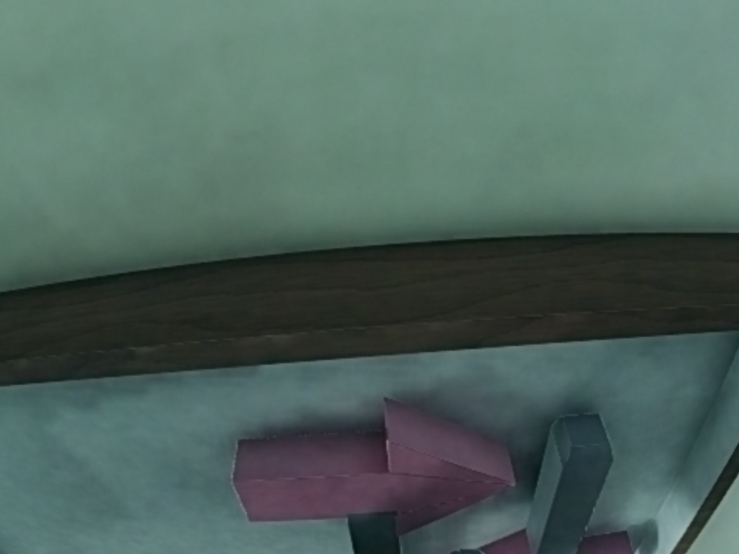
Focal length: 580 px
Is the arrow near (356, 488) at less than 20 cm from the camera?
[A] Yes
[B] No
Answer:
A
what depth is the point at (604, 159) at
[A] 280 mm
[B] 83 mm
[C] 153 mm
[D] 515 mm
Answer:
B
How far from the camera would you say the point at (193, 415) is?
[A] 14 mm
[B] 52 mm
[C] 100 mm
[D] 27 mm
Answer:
C
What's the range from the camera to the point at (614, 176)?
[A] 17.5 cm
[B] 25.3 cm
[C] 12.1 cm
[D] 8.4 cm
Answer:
D
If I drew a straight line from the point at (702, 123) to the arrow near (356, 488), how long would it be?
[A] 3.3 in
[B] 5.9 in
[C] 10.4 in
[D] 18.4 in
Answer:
A
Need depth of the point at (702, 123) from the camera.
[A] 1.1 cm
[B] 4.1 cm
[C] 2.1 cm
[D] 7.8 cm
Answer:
D
